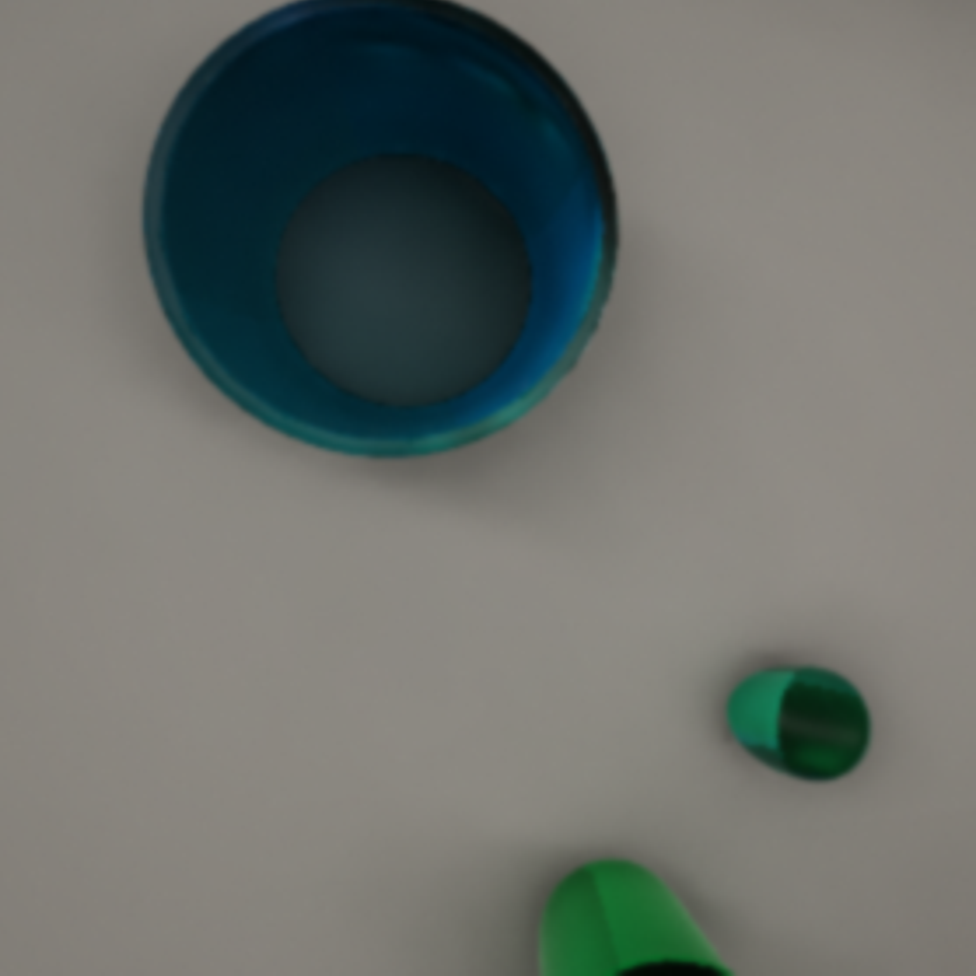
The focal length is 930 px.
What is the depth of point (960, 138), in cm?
31.5
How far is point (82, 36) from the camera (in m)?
0.275
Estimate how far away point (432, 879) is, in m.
0.294
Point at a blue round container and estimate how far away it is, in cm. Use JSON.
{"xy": [302, 236], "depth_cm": 28.3}
